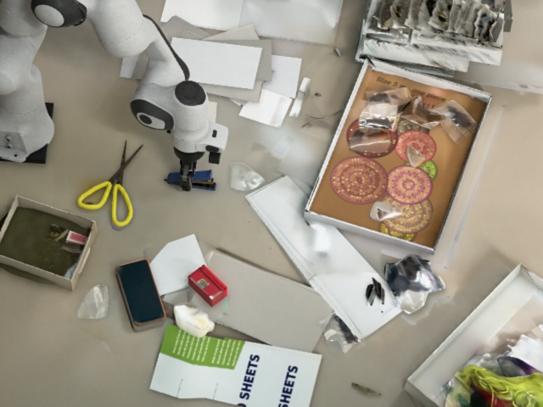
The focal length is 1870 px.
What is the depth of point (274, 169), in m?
4.545
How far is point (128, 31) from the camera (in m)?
4.045
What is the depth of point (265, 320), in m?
4.304
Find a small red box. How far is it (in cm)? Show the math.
Location: (213, 289)
Opposite edges: (193, 271), (222, 300)
Span in the image = sqrt((222 - 193)^2 + (300 - 271)^2) = 41 px
Real span ≈ 9.4 cm
Distance from the camera = focal length * real span / span in the image = 1870 * 9.4 / 41 = 428.7 cm
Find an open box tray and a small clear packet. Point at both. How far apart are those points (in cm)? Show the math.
Open box tray: at (346, 184), depth ≈ 451.7 cm
Small clear packet: at (344, 337), depth ≈ 428.8 cm
Difference across the image ≈ 35.4 cm
Depth difference = 451.7 - 428.8 = 22.9 cm
Distance = sqrt(difference across the image^2 + depth difference^2) = sqrt(35.4^2 + 22.9^2) = 42.2 cm
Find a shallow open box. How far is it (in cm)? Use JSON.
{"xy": [62, 264], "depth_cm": 436.0}
